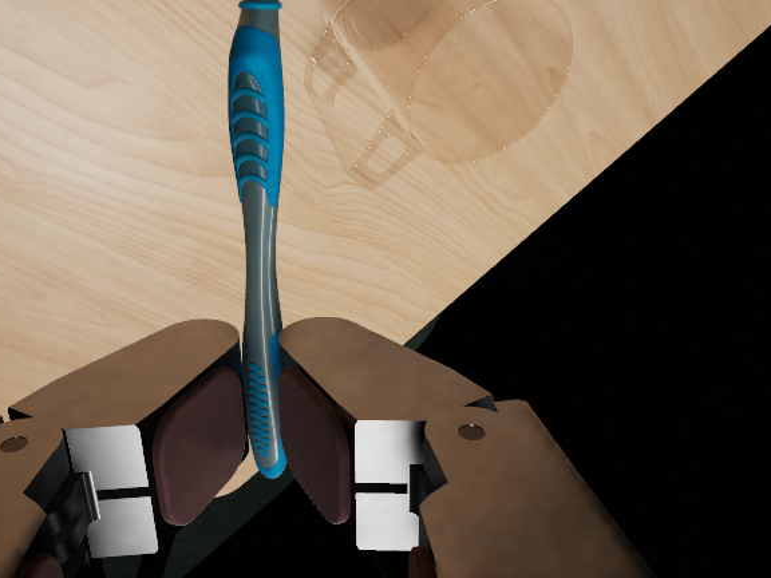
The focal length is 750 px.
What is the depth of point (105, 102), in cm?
35.2
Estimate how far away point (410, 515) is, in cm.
15.4
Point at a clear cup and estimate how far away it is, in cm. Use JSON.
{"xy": [414, 59], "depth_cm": 28.5}
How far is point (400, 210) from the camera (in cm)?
48.5
